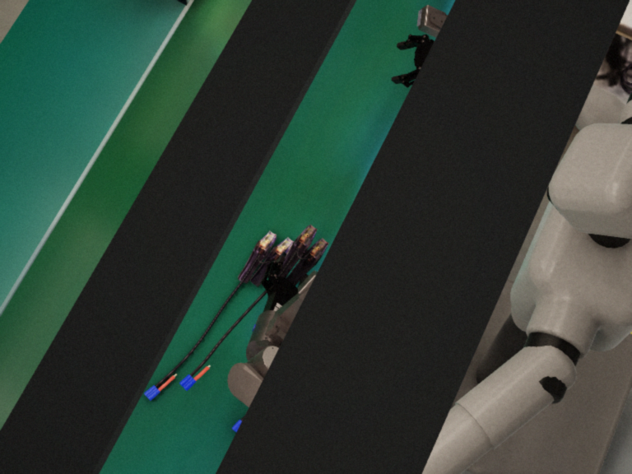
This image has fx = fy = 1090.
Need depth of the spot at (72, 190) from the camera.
222 centimeters.

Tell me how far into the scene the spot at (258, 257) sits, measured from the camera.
216 centimeters.

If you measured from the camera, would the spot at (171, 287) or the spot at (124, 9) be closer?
The spot at (171, 287).

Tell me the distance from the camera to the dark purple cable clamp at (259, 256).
216 centimeters.

